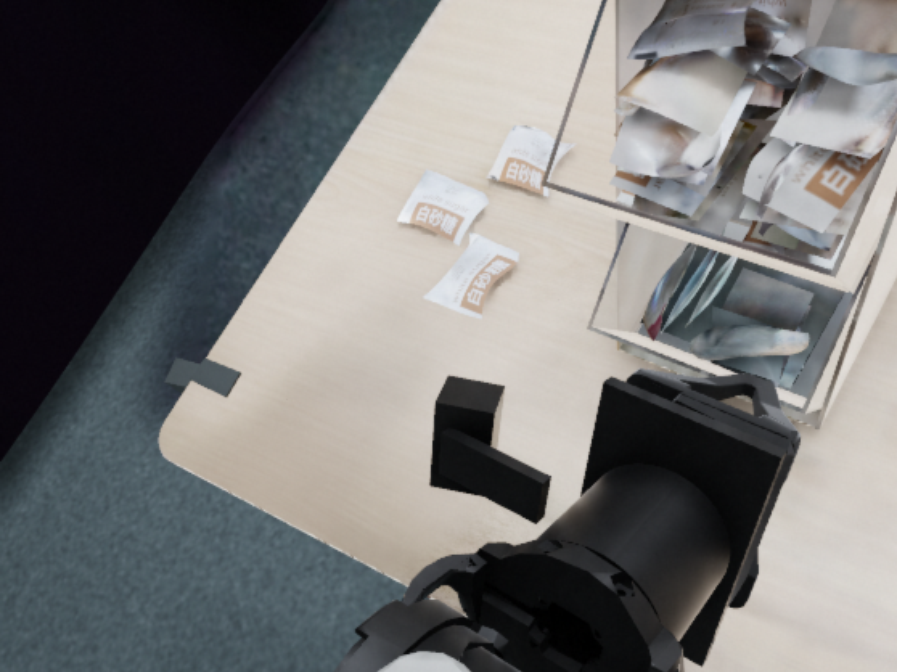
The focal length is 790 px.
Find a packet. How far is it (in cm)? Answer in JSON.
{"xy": [740, 336], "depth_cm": 43.8}
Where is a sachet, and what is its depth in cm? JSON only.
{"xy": [724, 8], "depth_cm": 33.6}
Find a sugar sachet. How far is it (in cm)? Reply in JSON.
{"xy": [854, 66], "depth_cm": 32.3}
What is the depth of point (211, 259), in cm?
165.4
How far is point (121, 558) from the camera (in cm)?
143.1
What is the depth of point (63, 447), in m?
1.563
